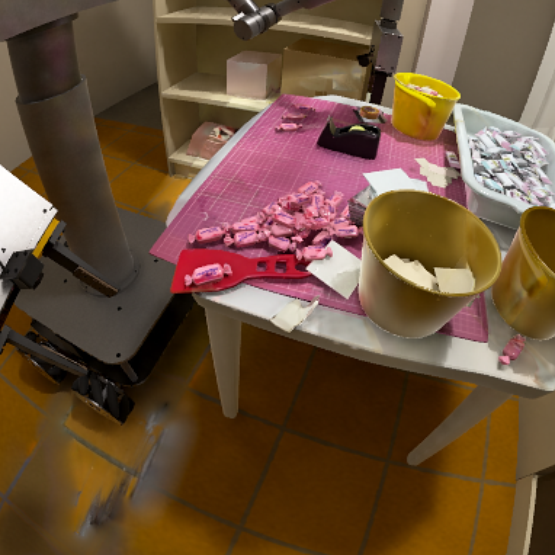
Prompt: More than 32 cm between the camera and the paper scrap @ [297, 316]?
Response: Yes.

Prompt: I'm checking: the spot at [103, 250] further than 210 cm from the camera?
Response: No.

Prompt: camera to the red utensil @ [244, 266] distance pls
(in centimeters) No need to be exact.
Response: 45 cm.

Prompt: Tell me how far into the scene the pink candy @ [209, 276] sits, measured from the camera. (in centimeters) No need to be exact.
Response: 43 cm.

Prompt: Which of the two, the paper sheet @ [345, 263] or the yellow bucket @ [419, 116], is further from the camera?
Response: The yellow bucket.

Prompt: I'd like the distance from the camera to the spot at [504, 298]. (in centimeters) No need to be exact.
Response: 41 cm.

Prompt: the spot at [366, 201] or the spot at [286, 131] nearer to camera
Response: The spot at [366, 201].

